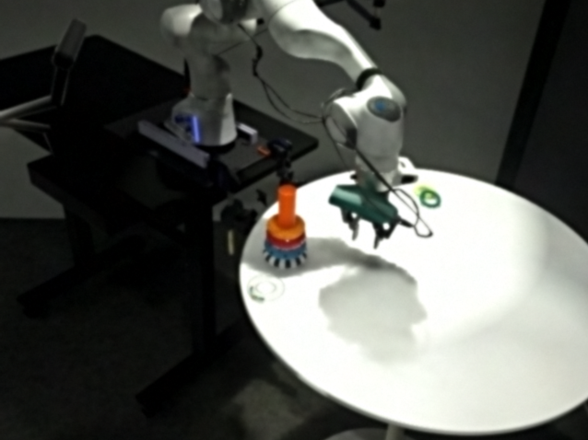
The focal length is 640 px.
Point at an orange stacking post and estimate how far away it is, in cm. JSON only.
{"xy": [288, 201], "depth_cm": 141.4}
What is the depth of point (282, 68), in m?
2.899
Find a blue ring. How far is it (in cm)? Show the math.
Position in the image: (272, 249)
Edges: (265, 248), (304, 250)
Span in the image = √((304 - 265)² + (250 - 248)²) = 39 px
Physical span ≈ 9.1 cm
Distance from the camera = focal length · physical span / span in the image = 640 · 9.1 / 39 = 149.3 cm
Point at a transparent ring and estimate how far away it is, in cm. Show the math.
Position in the image: (269, 296)
Edges: (246, 288), (284, 288)
Span in the image = 284 - 246 = 38 px
Physical span ≈ 8.4 cm
Distance from the camera = focal length · physical span / span in the image = 640 · 8.4 / 38 = 141.5 cm
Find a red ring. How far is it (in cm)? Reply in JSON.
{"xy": [283, 242], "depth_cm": 145.4}
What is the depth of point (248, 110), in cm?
216.0
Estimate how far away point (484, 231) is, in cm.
169.1
